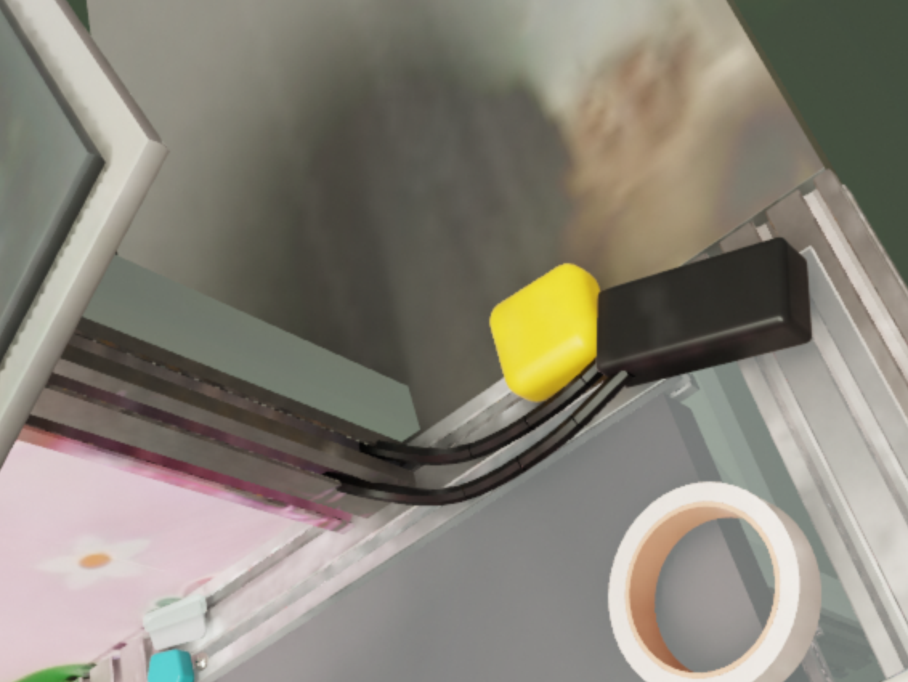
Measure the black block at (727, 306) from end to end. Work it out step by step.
Real size ~ 11.2 cm
Edge pixels: (596, 339), (808, 286)
Size in pixels = sqrt((808 - 596)**2 + (339 - 286)**2) = 219 px
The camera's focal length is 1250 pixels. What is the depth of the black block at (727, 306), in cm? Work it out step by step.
Depth = focal length * real size / size in pixels = 1250 * 11.2 / 219 = 63.9 cm
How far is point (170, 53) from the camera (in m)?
1.068
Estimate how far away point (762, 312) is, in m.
0.595
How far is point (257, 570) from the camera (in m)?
0.788
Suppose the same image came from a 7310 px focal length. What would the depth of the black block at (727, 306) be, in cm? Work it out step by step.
Depth = focal length * real size / size in pixels = 7310 * 11.2 / 219 = 373.8 cm
